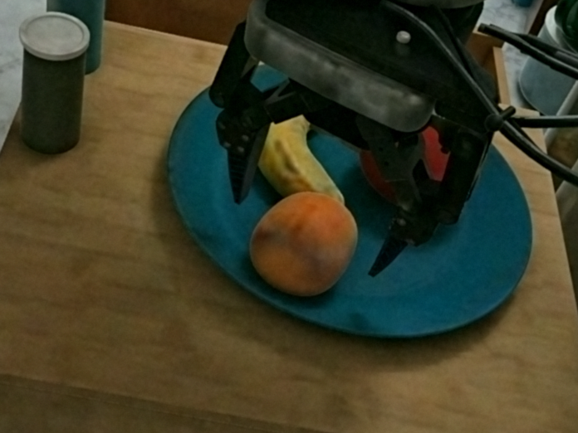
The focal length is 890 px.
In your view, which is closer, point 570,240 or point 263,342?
point 263,342

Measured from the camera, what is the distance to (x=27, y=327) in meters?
0.50

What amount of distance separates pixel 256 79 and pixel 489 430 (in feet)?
0.99

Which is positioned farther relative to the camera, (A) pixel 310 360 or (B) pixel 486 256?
(B) pixel 486 256

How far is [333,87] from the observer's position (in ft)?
1.23

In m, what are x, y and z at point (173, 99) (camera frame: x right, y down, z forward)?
(-0.085, -0.086, 0.651)

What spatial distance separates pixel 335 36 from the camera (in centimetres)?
36.3

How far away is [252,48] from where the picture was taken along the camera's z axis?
38.2 centimetres

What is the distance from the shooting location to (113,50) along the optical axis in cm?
67.4

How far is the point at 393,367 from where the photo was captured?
536 mm

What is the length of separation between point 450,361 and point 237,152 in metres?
0.18

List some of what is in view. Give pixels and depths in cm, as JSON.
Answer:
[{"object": "orange fruit", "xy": [309, 266], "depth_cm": 52.0}]

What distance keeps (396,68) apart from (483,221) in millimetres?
292

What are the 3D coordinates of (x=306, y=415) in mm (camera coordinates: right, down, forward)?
(10, 113, 500)

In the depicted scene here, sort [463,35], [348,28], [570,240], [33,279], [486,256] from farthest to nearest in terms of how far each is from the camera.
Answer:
1. [570,240]
2. [486,256]
3. [33,279]
4. [463,35]
5. [348,28]

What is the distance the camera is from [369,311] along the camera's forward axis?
21.66 inches

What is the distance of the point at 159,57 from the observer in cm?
68.0

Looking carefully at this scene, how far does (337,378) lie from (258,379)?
0.05 m
